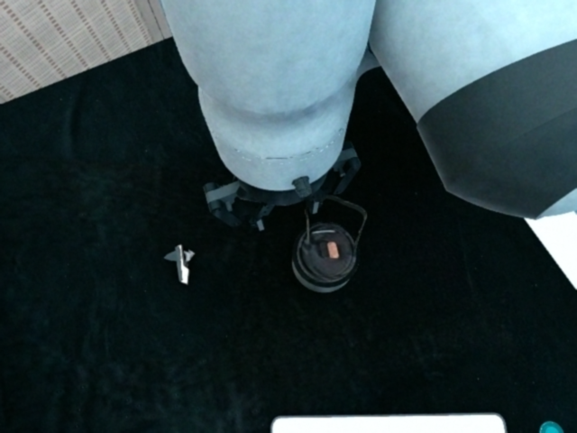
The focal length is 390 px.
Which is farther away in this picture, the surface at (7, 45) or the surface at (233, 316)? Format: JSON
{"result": "surface at (7, 45)"}
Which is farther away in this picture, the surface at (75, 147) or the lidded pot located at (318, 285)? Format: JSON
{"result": "surface at (75, 147)"}
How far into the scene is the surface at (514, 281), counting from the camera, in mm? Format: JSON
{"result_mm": 575}
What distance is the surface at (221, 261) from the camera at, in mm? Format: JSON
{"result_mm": 585}
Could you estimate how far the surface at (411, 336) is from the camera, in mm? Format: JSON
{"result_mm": 551}
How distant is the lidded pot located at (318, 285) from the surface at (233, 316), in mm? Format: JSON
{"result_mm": 138}
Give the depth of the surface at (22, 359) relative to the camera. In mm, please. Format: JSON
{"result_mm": 542}
